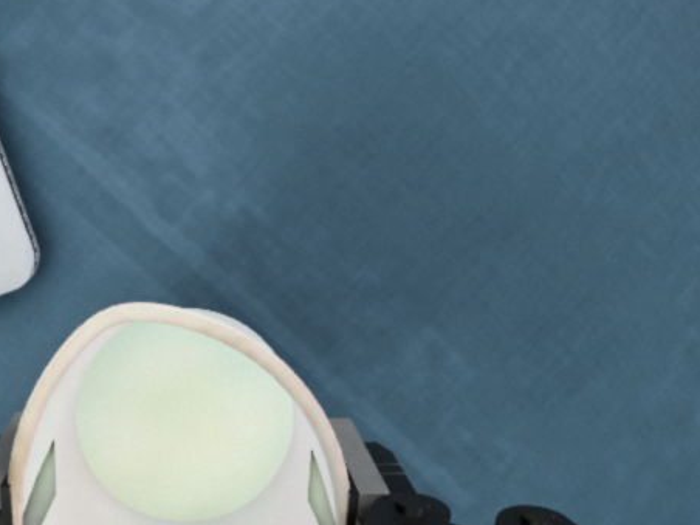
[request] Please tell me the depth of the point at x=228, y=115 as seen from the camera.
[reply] ~9.3 inches
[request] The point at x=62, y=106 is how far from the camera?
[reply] ~8.9 inches
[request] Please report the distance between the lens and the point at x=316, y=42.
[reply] ~9.3 inches
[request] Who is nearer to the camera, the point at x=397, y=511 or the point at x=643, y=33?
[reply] The point at x=397, y=511
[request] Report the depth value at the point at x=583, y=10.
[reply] ~9.9 inches
